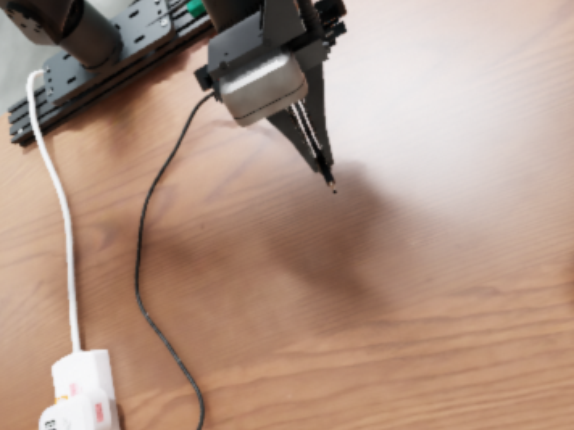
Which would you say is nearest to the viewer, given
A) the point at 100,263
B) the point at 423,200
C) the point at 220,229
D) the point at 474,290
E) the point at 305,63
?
the point at 305,63

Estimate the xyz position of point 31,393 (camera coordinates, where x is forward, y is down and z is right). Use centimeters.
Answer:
(46.4, 22.7, -32.3)

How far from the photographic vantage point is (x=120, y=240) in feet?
1.55

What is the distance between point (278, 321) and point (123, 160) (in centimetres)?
29.6

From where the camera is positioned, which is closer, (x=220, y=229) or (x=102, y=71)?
(x=220, y=229)

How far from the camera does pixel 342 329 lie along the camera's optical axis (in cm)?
35.6

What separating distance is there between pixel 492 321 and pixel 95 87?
53.5 cm

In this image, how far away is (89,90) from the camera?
521mm

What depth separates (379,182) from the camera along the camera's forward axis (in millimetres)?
378

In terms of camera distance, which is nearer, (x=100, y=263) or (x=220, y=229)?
(x=220, y=229)

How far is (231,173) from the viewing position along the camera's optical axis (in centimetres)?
43.9

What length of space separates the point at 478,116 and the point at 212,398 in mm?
375

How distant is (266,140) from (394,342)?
24.6 centimetres

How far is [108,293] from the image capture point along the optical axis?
0.46 meters

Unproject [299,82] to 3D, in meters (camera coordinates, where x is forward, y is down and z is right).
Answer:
(0.193, -0.064, 0.005)

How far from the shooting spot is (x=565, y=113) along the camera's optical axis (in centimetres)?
33.9

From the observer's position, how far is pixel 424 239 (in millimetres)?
352
